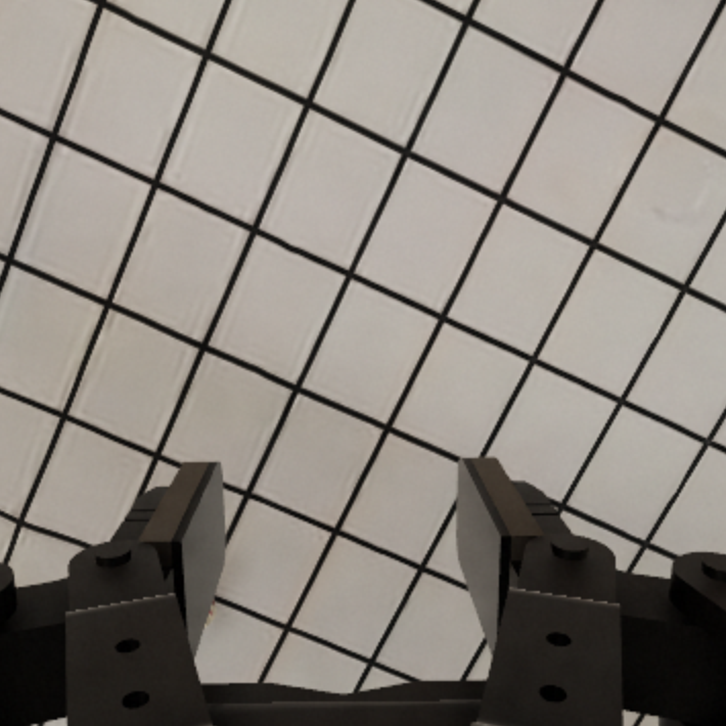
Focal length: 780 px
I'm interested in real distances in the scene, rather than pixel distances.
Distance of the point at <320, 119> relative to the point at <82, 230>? 0.093 metres
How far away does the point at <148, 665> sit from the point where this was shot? 0.076 metres
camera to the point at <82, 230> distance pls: 0.276 metres
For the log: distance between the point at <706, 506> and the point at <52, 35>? 0.296 metres
